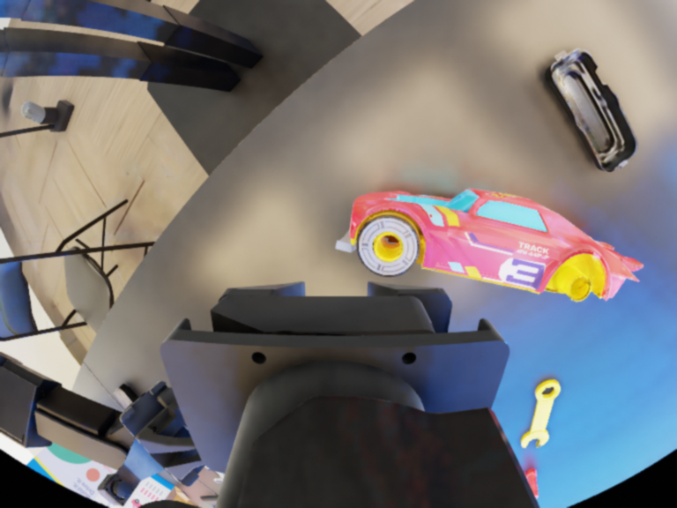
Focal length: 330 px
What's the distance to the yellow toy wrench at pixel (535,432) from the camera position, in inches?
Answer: 13.8 inches
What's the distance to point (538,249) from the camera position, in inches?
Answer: 7.5 inches
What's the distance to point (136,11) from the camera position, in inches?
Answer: 13.8 inches
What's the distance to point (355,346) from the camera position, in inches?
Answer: 3.2 inches
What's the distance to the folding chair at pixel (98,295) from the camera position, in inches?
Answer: 40.2 inches
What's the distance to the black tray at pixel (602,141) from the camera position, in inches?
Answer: 9.0 inches
